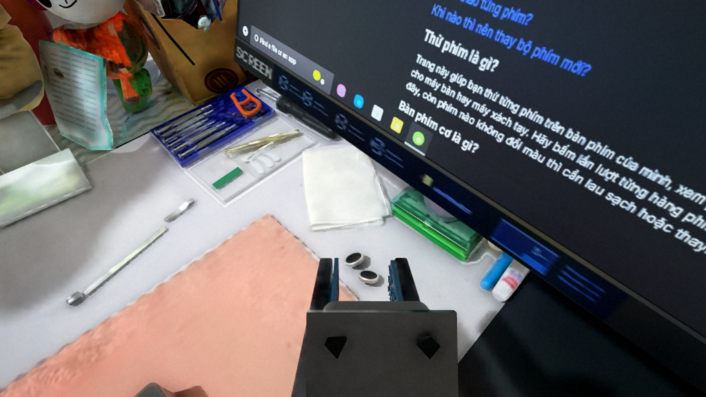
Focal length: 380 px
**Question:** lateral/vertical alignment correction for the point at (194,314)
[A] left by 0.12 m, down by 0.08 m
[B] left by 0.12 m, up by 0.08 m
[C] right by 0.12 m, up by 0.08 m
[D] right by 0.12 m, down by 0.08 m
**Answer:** A

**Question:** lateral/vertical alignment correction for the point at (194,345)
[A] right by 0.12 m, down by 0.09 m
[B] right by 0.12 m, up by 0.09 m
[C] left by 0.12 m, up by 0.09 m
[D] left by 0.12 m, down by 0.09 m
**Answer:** D

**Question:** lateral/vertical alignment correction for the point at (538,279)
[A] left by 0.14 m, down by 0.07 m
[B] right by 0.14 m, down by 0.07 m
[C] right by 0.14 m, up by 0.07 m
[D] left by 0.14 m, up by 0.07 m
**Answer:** B

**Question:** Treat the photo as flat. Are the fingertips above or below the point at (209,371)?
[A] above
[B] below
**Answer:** A

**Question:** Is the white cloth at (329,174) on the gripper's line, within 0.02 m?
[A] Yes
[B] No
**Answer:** B

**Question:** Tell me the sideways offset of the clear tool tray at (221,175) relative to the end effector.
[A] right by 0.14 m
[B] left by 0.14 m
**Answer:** B

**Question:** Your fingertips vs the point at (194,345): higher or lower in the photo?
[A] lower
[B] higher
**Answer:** B

